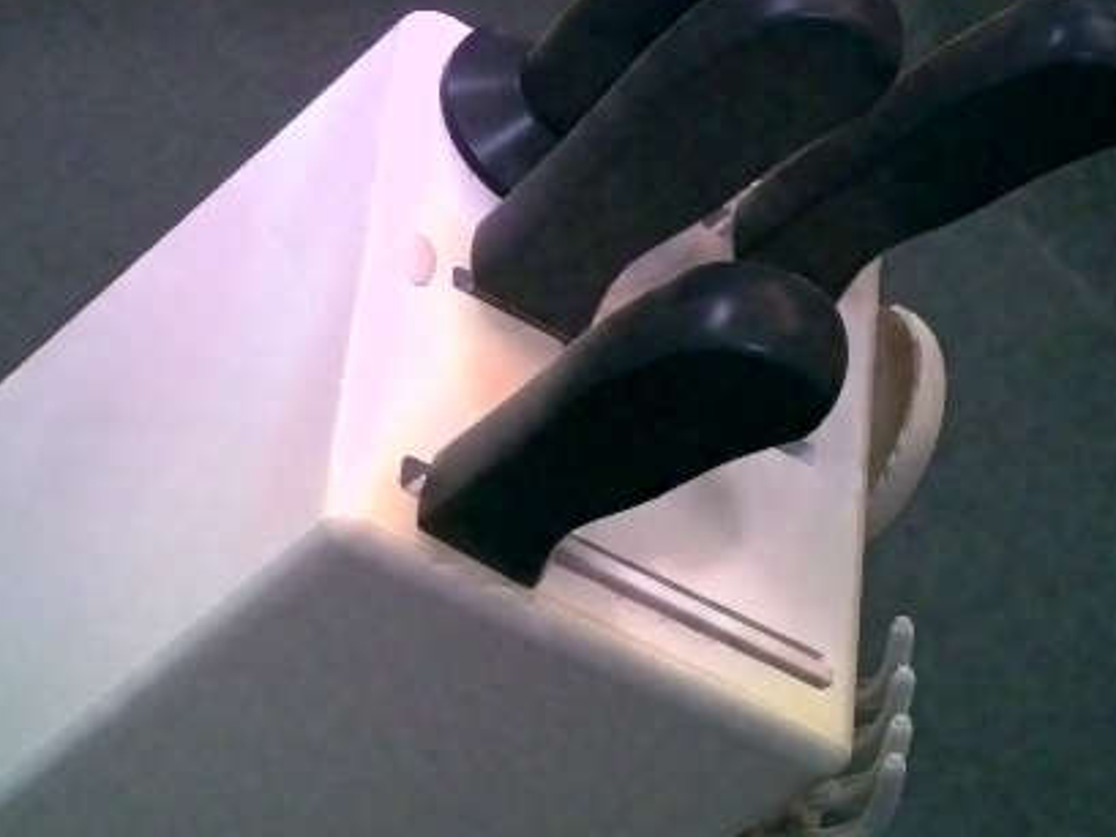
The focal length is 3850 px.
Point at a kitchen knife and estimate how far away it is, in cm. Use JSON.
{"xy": [839, 20], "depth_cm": 36.8}
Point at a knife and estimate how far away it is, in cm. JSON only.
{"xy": [560, 448], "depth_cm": 35.9}
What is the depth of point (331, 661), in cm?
39.2
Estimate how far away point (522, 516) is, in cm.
37.1
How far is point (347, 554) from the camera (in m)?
0.377
